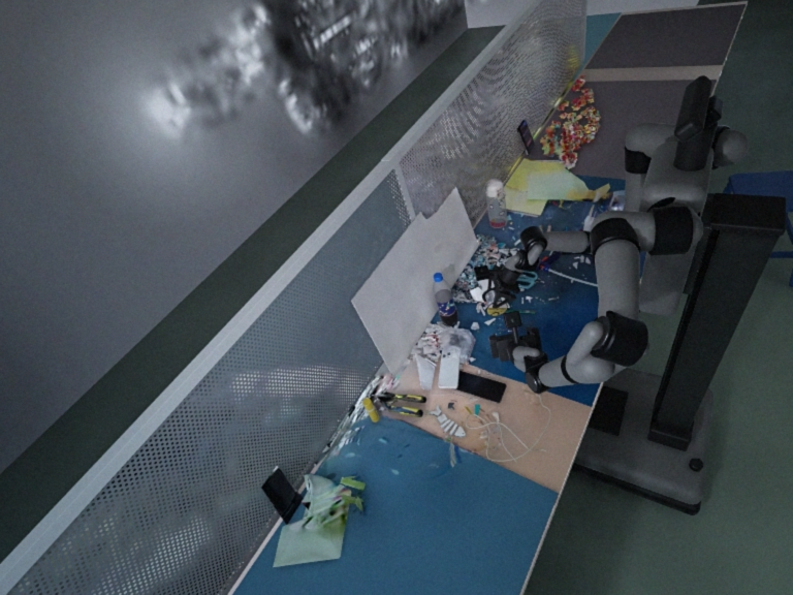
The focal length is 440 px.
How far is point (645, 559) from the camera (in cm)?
156.4
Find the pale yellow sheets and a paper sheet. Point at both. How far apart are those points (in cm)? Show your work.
Pale yellow sheets: at (512, 199), depth ≈ 190.4 cm
Paper sheet: at (587, 196), depth ≈ 178.9 cm
Gap in the image plane ≈ 27.4 cm
Depth gap = 190.4 - 178.9 = 11.5 cm
Straight-line distance = √(gap in the image plane² + depth gap²) = √(27.4² + 11.5²) = 29.7 cm
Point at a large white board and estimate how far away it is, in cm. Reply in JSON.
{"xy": [400, 296], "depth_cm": 143.2}
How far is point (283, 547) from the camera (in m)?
1.135
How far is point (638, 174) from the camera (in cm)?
112.6
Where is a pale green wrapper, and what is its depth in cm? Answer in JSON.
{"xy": [318, 519], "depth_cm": 118.4}
